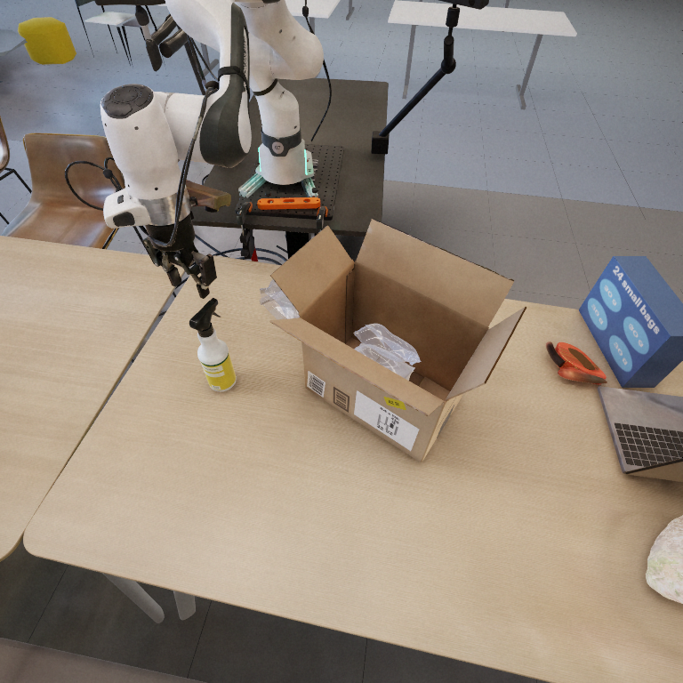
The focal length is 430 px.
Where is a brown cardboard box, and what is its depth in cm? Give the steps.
Pixel: (416, 283)
Edge pixels: (329, 404), (432, 244)
Apparent size = sqrt((432 - 329)^2 + (404 - 244)^2) = 190 px
True size: about 42.6 cm
Depth = focal length * true size / apparent size = 430 * 42.6 / 190 = 96.4 cm
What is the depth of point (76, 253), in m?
1.388
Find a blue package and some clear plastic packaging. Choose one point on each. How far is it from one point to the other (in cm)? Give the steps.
Blue package: pixel (640, 313), depth: about 101.8 cm
Clear plastic packaging: pixel (393, 348), depth: about 101.4 cm
Gap in the image plane: about 58.9 cm
Depth gap = 101.8 - 101.4 = 0.4 cm
Straight-line distance = sqrt(gap in the image plane^2 + depth gap^2) = sqrt(58.9^2 + 0.4^2) = 58.9 cm
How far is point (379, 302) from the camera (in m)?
1.012
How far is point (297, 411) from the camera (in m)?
1.028
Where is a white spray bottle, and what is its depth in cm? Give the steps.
Pixel: (220, 376)
Edge pixels: (202, 364), (230, 356)
Apparent size = sqrt((230 - 202)^2 + (364 - 356)^2) = 29 px
True size: about 6.4 cm
Depth = focal length * true size / apparent size = 430 * 6.4 / 29 = 94.9 cm
